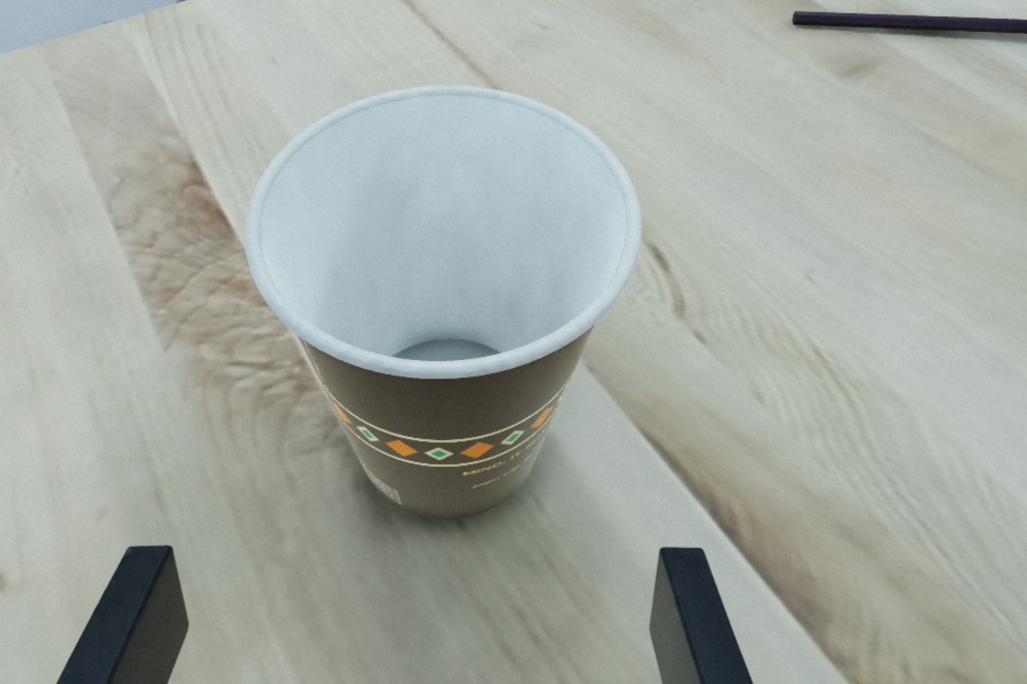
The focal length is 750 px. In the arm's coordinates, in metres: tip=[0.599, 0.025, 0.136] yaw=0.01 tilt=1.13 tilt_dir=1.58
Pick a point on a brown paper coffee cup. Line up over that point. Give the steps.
Brown paper coffee cup: pixel (470, 198)
Going straight down, the gripper lands at: (436, 639)
Offset right in the picture ≈ 0.010 m
Offset up in the picture ≈ 0.101 m
Picture right, in the arm's axes = (cos(yaw), sin(yaw)) = (cos(0.01), sin(0.01)) = (1.000, 0.010)
Picture up, in the arm's axes = (-sin(yaw), cos(yaw)) = (-0.010, 1.000)
Move = offset right · picture right + offset up · picture up = 0.010 · (1.000, 0.010) + 0.101 · (-0.010, 1.000) = (0.009, 0.101) m
Goal = tip + move = (0.599, 0.025) + (0.009, 0.101) = (0.608, 0.126) m
Length of the move = √(0.009² + 0.101²) = 0.101 m
Lined up before moving (within 0.02 m)? 0.101 ≥ 0.02, so no
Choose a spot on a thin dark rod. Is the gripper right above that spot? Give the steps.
Thin dark rod: pixel (967, 26)
Going straight down, the gripper lands at: (436, 639)
Offset right in the picture ≈ 0.271 m
Offset up in the picture ≈ 0.292 m
Picture right, in the arm's axes = (cos(yaw), sin(yaw)) = (cos(0.01), sin(0.01)) = (1.000, 0.010)
Picture up, in the arm's axes = (-sin(yaw), cos(yaw)) = (-0.010, 1.000)
Move = offset right · picture right + offset up · picture up = 0.271 · (1.000, 0.010) + 0.292 · (-0.010, 1.000) = (0.268, 0.295) m
Goal = tip + move = (0.599, 0.025) + (0.268, 0.295) = (0.867, 0.320) m
Length of the move = √(0.268² + 0.295²) = 0.399 m
Lined up (within 0.02 m)? 0.399 ≥ 0.02, so no
